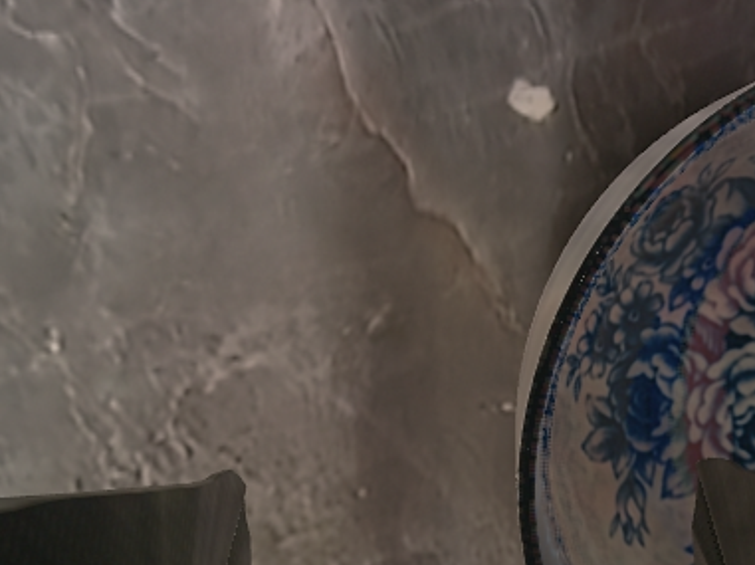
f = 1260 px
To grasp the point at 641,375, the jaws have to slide right.
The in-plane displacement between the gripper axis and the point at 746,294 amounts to 2 inches to the right and 0 inches up.
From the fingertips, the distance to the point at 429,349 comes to 4 inches.
